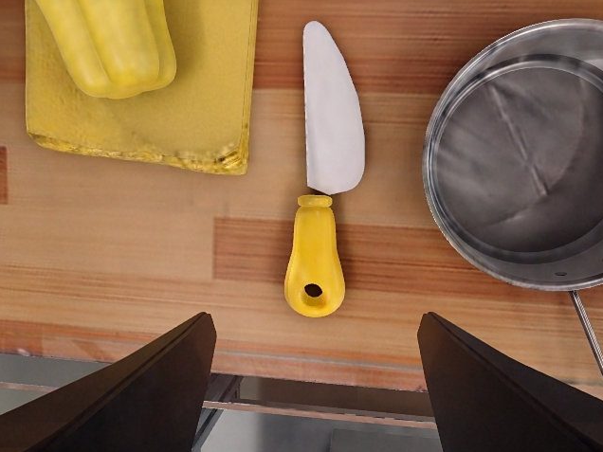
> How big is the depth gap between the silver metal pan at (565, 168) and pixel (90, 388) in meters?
The silver metal pan at (565, 168) sits 0.116 meters further back.
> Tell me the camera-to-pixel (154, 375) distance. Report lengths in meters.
0.078 meters, roughly.
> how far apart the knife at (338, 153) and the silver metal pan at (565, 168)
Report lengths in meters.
Roughly 0.098 meters in a straight line.
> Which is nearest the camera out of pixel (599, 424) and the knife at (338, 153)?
Pixel (599, 424) is closest.
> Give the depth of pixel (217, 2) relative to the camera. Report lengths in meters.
Roughly 0.192 meters.
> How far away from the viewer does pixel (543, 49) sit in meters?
Somewhere near 0.170 meters.
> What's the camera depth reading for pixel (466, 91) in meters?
Estimated at 0.184 meters.
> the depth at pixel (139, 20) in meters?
Around 0.165 meters.
